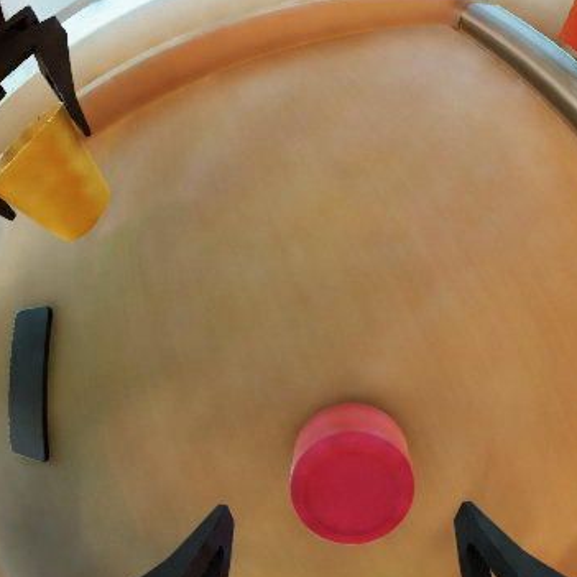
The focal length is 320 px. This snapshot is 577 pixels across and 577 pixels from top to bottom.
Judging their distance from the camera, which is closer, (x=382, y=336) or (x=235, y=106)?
(x=382, y=336)

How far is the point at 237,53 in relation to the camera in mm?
347

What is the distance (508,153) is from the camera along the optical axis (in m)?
0.247

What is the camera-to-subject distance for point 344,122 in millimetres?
288

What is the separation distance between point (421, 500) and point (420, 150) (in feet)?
0.957

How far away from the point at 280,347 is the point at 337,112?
241mm

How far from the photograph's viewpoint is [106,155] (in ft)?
1.131

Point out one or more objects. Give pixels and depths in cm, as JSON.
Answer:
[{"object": "crimson plastic cup", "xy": [350, 495], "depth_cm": 11.1}, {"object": "yellow plastic cup", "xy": [45, 170], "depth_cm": 14.9}, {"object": "phone", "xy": [36, 331], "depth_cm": 26.4}]

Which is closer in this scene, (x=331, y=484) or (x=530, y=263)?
(x=331, y=484)

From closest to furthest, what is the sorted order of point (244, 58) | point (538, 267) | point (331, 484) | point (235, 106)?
1. point (331, 484)
2. point (538, 267)
3. point (235, 106)
4. point (244, 58)

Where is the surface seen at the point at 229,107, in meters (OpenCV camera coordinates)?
(-0.074, -0.207, 0.327)

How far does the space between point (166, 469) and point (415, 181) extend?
0.309 m

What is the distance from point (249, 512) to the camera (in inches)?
7.34

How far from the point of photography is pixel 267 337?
0.745 feet

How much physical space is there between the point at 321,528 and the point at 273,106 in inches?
14.41

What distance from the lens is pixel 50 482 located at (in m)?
0.217

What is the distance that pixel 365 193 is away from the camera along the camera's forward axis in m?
0.254

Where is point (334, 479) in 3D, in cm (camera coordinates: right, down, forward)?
(1.7, 7.8, 11.5)
